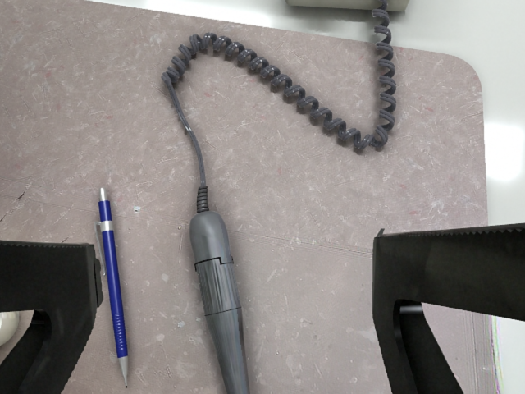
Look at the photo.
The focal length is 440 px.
- You're trying to reach the coiled handpiece cord at (176, 61). Move left or right? Answer in JSON.
- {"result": "left"}
- find the forward offset of the blue pen at (107, 213) from the fingertips along the gripper's pointing direction
Measure in cm. A rough figure will do. Answer in JSON.
- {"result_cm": 27}
- The grey rotary handpiece at (223, 291), left of the hand or right of it? Answer in JSON.
- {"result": "left"}
- Lateral shift needed to align the end effector with the blue pen at (107, 213), in cm? A rough figure will do. Answer in JSON. Count right as positive.
- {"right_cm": -14}
- Find: distance between gripper tips and point (108, 355). Measure in cm. A rough figure will do. Answer in JSON.
- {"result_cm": 31}
- How far is point (341, 256) laterally from where the fingertips are, in cm? A rough figure will do. Answer in JSON. Use signs: + is right.
- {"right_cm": 5}
- Along the tool's pointing axis, how far past the tip is the coiled handpiece cord at (176, 61), in cm? A rough figure will do. Answer in JSON.
- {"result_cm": 32}
